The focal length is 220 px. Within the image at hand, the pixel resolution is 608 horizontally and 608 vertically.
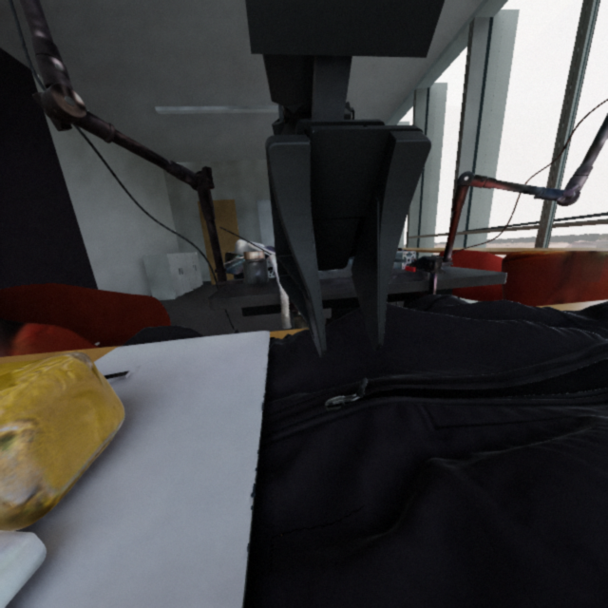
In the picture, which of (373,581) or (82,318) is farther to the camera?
(82,318)

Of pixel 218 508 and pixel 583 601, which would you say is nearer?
pixel 583 601

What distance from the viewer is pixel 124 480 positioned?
116 millimetres

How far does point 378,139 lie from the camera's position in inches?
4.61

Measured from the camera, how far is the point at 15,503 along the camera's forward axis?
0.297 feet

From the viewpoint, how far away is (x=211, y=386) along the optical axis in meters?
0.190

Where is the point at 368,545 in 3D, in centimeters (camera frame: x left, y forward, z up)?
(-2.4, 8.4, -9.2)

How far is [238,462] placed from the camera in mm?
121

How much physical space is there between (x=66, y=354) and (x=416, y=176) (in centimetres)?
21.6

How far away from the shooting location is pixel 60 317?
3.879ft

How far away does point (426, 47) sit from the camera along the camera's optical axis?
11.2 centimetres

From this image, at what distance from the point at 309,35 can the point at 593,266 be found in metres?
1.302

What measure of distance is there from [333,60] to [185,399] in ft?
0.803

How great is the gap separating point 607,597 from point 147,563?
0.486ft

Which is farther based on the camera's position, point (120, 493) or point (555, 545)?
point (120, 493)

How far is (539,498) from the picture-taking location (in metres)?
0.085

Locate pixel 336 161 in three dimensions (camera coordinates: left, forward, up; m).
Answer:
(-0.018, 0.123, 0.079)
